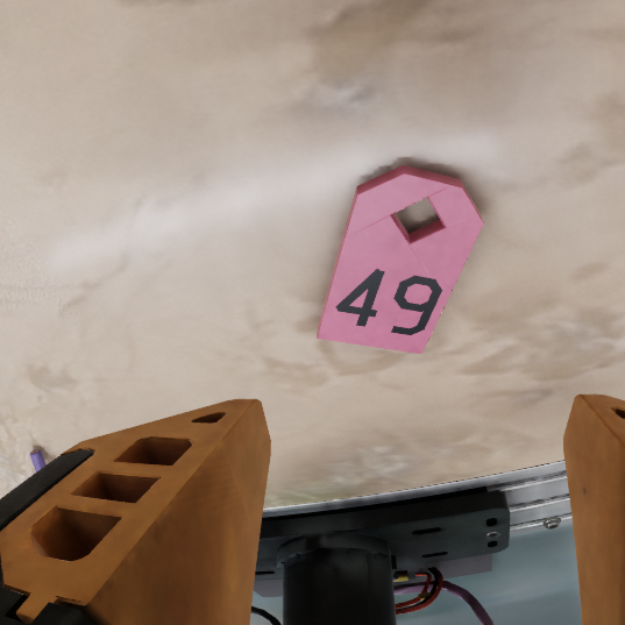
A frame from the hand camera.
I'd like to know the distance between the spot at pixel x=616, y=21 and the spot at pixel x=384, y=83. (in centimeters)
6.0 cm.
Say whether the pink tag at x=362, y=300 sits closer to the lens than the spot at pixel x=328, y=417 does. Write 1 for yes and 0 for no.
1
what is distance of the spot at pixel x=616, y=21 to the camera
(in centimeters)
9.7 cm.
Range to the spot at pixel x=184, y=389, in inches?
7.7 in.
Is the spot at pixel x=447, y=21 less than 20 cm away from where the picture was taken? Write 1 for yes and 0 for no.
1
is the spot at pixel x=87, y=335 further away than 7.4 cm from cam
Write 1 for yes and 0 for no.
1
